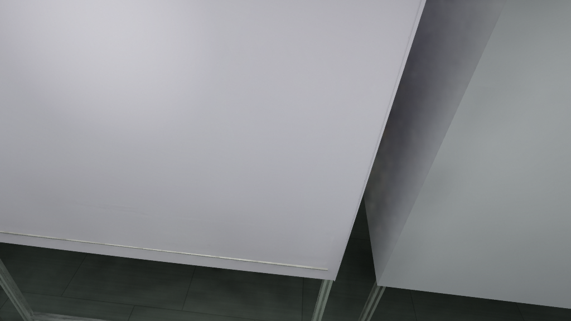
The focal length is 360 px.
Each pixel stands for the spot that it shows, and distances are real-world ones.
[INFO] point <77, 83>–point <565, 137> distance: 111.2 centimetres.
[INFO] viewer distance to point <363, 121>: 82.9 centimetres.
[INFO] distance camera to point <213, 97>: 80.7 centimetres.
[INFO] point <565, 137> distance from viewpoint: 82.0 centimetres.
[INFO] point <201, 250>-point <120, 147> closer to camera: Point <120, 147>.
